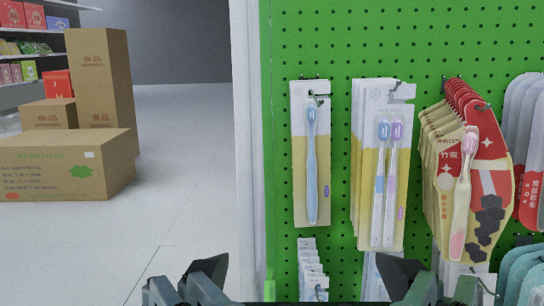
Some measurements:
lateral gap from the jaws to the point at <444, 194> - 21.5 cm right.
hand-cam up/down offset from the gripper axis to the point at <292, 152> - 3.6 cm up.
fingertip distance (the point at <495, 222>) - 42.1 cm.
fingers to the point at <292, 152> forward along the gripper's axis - 41.5 cm.
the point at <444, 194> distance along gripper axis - 33.5 cm.
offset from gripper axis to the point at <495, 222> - 27.5 cm right and 5.2 cm down.
